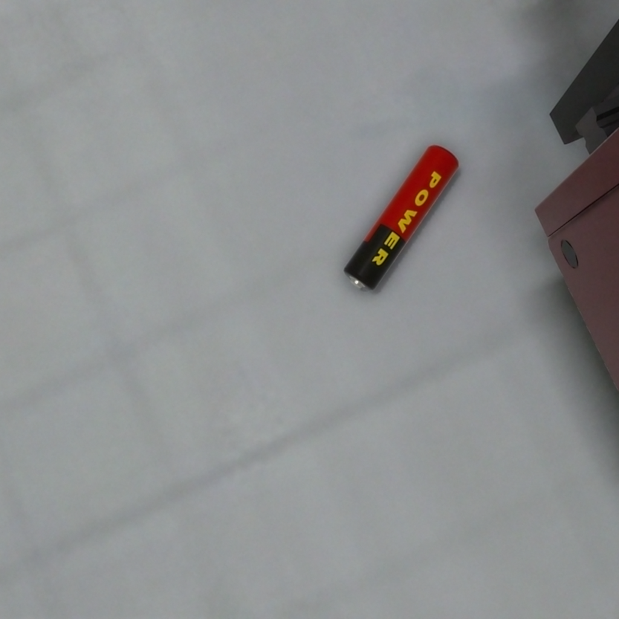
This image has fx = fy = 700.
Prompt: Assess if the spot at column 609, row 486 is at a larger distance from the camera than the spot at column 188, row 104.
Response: nope

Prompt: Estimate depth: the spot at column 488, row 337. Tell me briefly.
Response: 19.0 cm from the camera.

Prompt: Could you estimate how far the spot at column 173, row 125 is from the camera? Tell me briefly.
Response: Roughly 20.8 cm from the viewpoint.

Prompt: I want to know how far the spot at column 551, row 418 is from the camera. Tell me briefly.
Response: It's about 18.5 cm away.

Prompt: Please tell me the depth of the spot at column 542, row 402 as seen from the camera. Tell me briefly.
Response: Roughly 18.6 cm.

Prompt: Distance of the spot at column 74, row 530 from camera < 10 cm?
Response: nope

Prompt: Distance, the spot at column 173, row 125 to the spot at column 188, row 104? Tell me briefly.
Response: roughly 0.8 cm

